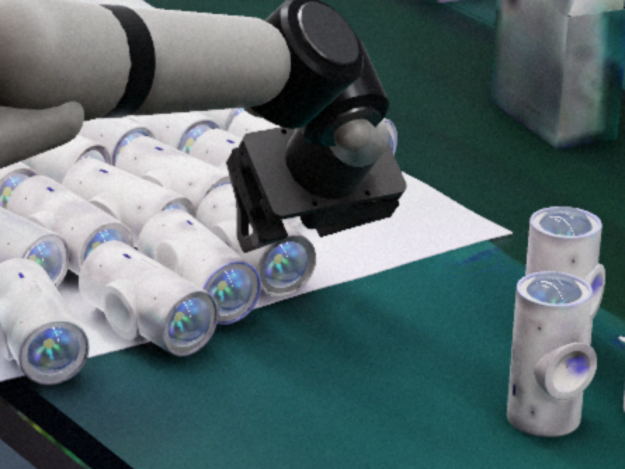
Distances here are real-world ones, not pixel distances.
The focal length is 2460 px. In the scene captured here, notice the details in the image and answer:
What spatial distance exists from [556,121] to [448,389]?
1.384 ft

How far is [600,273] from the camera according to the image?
1.653 meters

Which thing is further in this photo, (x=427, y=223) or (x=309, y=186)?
(x=427, y=223)

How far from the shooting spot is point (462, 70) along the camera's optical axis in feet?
7.022

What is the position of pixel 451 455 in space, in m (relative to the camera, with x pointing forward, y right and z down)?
(1.550, 0.088, 0.140)

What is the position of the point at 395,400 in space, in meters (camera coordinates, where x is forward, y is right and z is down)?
(1.611, 0.054, 0.109)

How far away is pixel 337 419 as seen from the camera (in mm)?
1587

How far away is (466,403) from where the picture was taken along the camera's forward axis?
63.40 inches

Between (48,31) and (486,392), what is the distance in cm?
46.2

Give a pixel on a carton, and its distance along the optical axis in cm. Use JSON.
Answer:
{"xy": [569, 28], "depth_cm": 194.8}

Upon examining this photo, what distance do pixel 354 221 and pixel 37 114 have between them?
42.0cm

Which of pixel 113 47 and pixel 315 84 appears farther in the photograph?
pixel 315 84

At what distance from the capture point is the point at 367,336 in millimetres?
1690

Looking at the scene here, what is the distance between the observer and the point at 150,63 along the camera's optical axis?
4.467ft

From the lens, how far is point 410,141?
1.999 meters

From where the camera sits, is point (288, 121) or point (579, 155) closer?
point (288, 121)

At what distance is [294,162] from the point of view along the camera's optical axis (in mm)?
1622

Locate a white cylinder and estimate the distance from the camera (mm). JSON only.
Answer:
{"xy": [541, 318], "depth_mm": 1536}

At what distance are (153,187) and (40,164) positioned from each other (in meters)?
0.118
